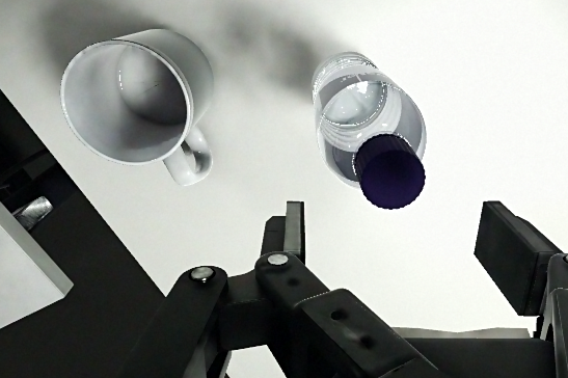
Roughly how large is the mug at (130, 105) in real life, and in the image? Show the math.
Real span ≈ 10.3 cm
Endpoints: (61, 105), (207, 107)
Apparent span = sqrt((207 - 61)^2 + (107 - 105)^2) = 146 px
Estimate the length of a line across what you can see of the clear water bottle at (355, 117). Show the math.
Real span ≈ 5.5 cm
Endpoints: (316, 137), (406, 93)
Apparent span = sqrt((406 - 316)^2 + (137 - 93)^2) = 100 px
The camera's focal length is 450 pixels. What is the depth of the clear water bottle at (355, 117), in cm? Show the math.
Depth = focal length * real span / apparent span = 450 * 5.5 / 100 = 24.8 cm
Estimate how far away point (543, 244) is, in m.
0.129
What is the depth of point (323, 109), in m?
0.258
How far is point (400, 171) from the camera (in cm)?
19.7
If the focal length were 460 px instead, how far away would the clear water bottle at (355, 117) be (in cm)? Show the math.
Depth = focal length * real span / apparent span = 460 * 5.5 / 100 = 25.3 cm
